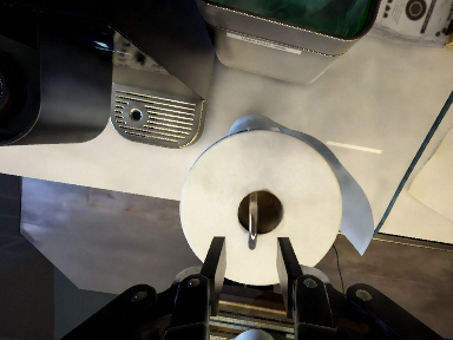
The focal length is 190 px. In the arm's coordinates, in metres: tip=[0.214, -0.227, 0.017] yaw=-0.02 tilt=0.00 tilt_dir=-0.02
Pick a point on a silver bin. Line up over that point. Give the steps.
Silver bin: pixel (270, 63)
Where the gripper would land: (251, 237)
Error right in the picture ≈ 0.039 m
Error up in the picture ≈ 0.213 m
Picture right, in the arm's axes = (cos(yaw), sin(yaw)) = (cos(-0.02), sin(-0.02)) = (1.000, -0.020)
Picture up, in the arm's axes = (-sin(yaw), cos(yaw)) = (0.020, 1.000)
Move = error right * picture right + error up * picture up = 0.039 * (1.000, -0.020) + 0.213 * (0.020, 1.000) = (0.043, 0.212) m
Target = tip + move = (0.214, -0.227) + (0.043, 0.212) = (0.257, -0.015) m
Length of the move = sqrt(0.043^2 + 0.212^2) = 0.216 m
Already lined up (within 0.02 m)? 0.216 >= 0.02, so no
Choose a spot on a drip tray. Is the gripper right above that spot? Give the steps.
Drip tray: pixel (145, 125)
Where the gripper would land: (251, 237)
Error right in the picture ≈ -0.234 m
Error up in the picture ≈ 0.098 m
Picture right, in the arm's axes = (cos(yaw), sin(yaw)) = (cos(-0.02), sin(-0.02)) = (1.000, -0.020)
Picture up, in the arm's axes = (-sin(yaw), cos(yaw)) = (0.020, 1.000)
Move = error right * picture right + error up * picture up = -0.234 * (1.000, -0.020) + 0.098 * (0.020, 1.000) = (-0.232, 0.103) m
Target = tip + move = (0.214, -0.227) + (-0.232, 0.103) = (-0.018, -0.124) m
Length of the move = sqrt((-0.232)^2 + 0.103^2) = 0.254 m
Lined up (within 0.02 m)? 0.254 >= 0.02, so no
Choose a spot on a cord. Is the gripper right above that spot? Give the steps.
Cord: pixel (441, 115)
Where the gripper would land: (251, 237)
Error right in the picture ≈ 0.344 m
Error up in the picture ≈ 0.112 m
Picture right, in the arm's axes = (cos(yaw), sin(yaw)) = (cos(-0.02), sin(-0.02)) = (1.000, -0.020)
Picture up, in the arm's axes = (-sin(yaw), cos(yaw)) = (0.020, 1.000)
Move = error right * picture right + error up * picture up = 0.344 * (1.000, -0.020) + 0.112 * (0.020, 1.000) = (0.346, 0.105) m
Target = tip + move = (0.214, -0.227) + (0.346, 0.105) = (0.560, -0.122) m
Length of the move = sqrt(0.346^2 + 0.105^2) = 0.362 m
Lined up (within 0.02 m)? 0.362 >= 0.02, so no
